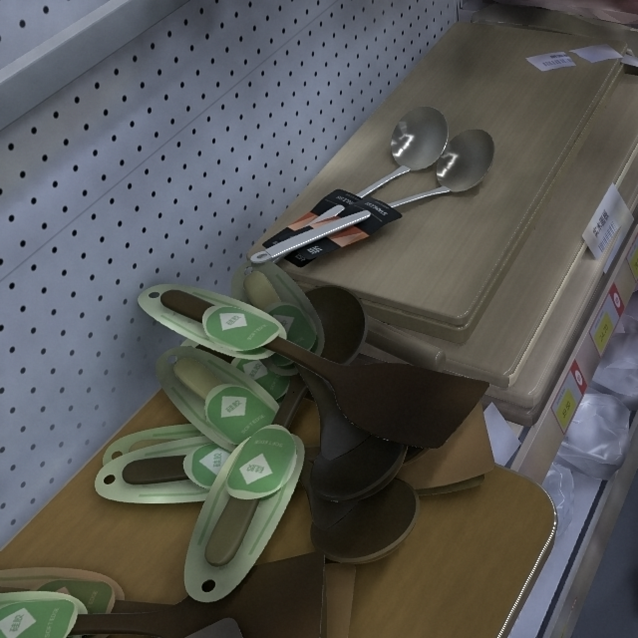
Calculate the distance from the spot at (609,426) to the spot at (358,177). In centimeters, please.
approx. 50.1 cm
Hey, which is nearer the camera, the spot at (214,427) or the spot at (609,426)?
the spot at (214,427)
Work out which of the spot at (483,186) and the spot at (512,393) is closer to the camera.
the spot at (512,393)
